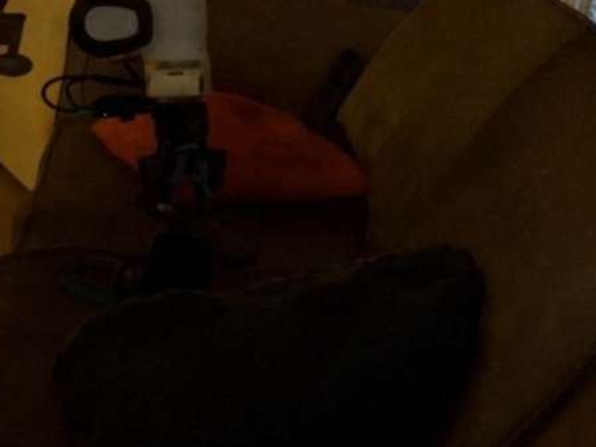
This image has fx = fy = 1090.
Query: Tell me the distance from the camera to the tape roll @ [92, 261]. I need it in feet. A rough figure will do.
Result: Approx. 5 ft
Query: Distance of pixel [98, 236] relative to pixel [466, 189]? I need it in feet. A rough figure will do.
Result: Approx. 2 ft
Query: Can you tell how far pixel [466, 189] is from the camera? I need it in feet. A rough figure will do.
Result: Approx. 5 ft
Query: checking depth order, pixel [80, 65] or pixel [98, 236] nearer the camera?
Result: Pixel [98, 236]
